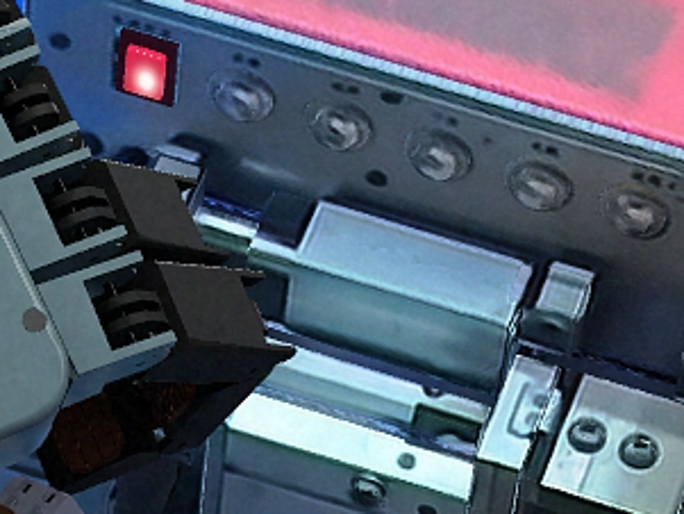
Q1. Can you measure the surface at (67, 483) to the surface at (10, 428)? Tell me briefly.
A1. About 10.4 centimeters apart.

Q2. How far is the surface at (207, 249) from me, looking through this camera? Tell me briefly.
A2. Close to 115.2 centimeters.

Q3. I'm wondering how far the surface at (151, 205) is from the surface at (207, 249). Tell me briefly.
A3. That's roughly 2.5 centimeters.

Q4. How far back from the lens is the surface at (3, 64)? Tell me briefly.
A4. It's about 111.2 centimeters away.

